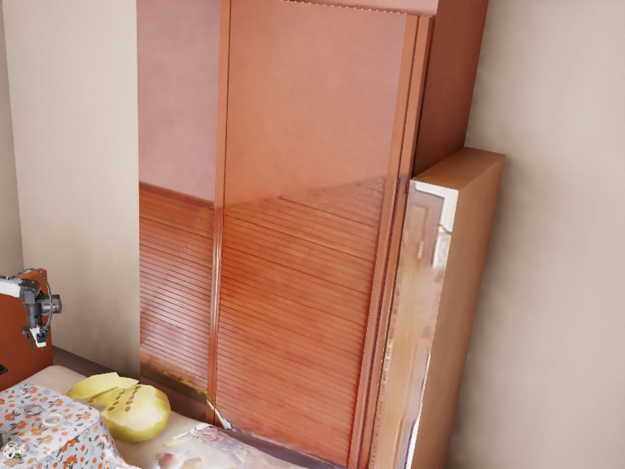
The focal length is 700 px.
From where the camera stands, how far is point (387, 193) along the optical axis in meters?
2.385

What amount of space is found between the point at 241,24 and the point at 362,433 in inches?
63.11

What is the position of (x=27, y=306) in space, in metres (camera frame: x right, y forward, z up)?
(-1.097, 2.705, -0.277)

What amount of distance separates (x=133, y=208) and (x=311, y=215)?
1630 mm

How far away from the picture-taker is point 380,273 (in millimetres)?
2490

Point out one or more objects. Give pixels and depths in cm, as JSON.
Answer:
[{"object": "yellow plush pillow", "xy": [138, 421], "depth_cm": 281.3}]

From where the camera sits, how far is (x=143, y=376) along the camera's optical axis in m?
3.342

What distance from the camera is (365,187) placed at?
2.428m

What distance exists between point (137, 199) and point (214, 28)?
1.501 m

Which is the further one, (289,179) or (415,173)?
(289,179)

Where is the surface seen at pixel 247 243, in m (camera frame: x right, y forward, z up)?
(-0.253, 2.755, -0.033)

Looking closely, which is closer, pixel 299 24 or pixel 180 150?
pixel 299 24

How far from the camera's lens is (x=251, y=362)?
115.21 inches

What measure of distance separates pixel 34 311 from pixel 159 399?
610mm

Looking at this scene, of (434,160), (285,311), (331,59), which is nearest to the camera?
(331,59)

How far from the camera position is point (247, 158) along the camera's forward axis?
263.8 cm

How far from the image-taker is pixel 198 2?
101.50 inches

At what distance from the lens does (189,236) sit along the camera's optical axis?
9.631 feet
